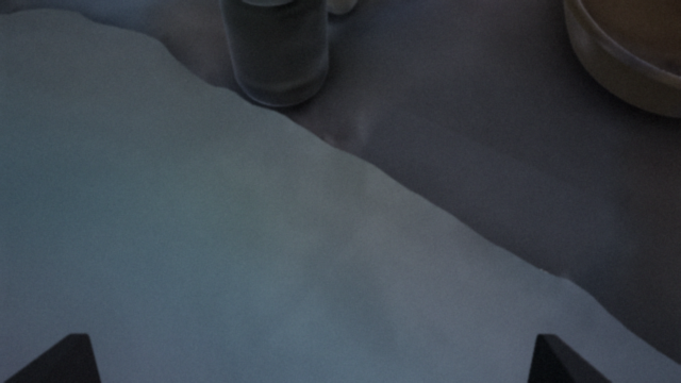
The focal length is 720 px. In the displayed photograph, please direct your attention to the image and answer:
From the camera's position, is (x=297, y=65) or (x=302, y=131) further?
(x=297, y=65)

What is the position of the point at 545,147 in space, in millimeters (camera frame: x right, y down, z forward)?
(106, -23, 374)

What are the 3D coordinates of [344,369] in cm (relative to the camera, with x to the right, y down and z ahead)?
(0.1, 5.2, 21.0)

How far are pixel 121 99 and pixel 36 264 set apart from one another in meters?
0.104

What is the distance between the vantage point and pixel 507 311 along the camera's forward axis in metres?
0.243

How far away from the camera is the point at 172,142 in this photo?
0.288 m

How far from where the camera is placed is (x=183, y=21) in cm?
41.2

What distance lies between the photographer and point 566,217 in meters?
0.357

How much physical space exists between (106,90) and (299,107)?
0.336 ft

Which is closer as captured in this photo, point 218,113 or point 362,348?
point 362,348

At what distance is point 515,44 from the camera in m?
0.404

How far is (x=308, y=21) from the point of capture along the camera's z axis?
33.4cm

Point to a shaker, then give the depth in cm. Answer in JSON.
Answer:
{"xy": [270, 68], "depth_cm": 35.4}

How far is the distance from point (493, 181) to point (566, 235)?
0.146 ft

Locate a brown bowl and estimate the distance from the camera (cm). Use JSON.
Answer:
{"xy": [624, 80], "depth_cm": 35.5}

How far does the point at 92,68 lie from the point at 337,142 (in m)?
0.126

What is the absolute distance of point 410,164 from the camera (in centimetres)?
37.0

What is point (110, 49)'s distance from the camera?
0.360 metres
